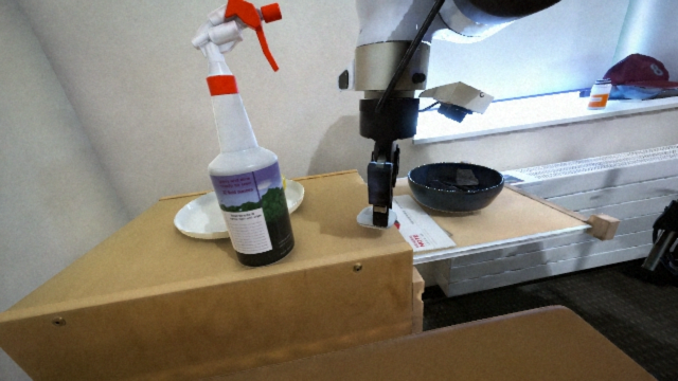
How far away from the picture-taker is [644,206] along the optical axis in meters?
0.877

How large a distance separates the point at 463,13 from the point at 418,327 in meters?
0.431

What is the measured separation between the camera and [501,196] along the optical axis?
20.65 inches

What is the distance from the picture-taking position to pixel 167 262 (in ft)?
1.191

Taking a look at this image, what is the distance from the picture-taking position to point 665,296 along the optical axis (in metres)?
0.984

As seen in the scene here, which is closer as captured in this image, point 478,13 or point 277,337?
point 478,13

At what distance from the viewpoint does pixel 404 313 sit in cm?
37.2

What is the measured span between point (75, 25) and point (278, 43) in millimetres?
475

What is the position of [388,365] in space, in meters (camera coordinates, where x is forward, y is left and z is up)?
(0.230, -0.048, -0.173)

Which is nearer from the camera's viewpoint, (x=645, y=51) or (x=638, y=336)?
(x=638, y=336)

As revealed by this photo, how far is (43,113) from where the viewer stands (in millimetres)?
552

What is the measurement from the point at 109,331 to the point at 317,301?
27.4 cm

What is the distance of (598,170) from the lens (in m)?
0.788

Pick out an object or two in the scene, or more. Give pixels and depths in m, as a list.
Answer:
- spray bottle (248,189): 0.283 m
- cabinet drawer (416,296): 0.367 m
- maroon baseball cap (652,76): 0.947 m
- dark blue bowl (492,184): 0.497 m

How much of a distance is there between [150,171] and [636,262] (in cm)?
213.4

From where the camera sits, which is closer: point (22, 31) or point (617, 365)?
point (617, 365)

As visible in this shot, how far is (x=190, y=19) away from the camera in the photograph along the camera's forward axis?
0.589 meters

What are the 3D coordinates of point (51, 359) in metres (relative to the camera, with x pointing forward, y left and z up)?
(0.312, 0.384, -0.226)
